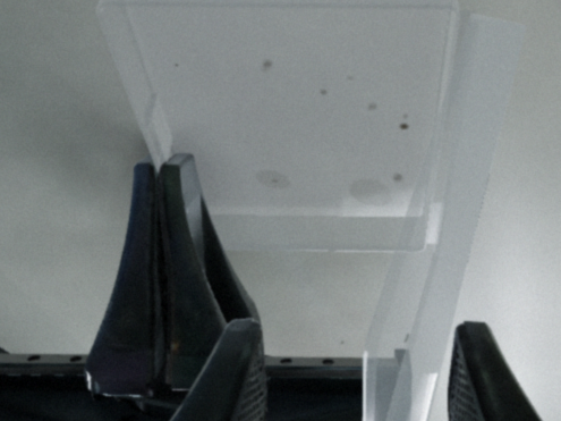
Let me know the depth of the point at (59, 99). From the lens, the point at (59, 99) is about 22.4 centimetres away.
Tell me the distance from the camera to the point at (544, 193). The distance from the camera to the point at (544, 193) is 23.9 centimetres.
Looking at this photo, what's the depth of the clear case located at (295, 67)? The camera sees the clear case located at (295, 67) at a depth of 20.0 centimetres.
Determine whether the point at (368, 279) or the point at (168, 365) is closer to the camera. From the camera's viewpoint, the closer of the point at (368, 279) and the point at (168, 365) is the point at (168, 365).
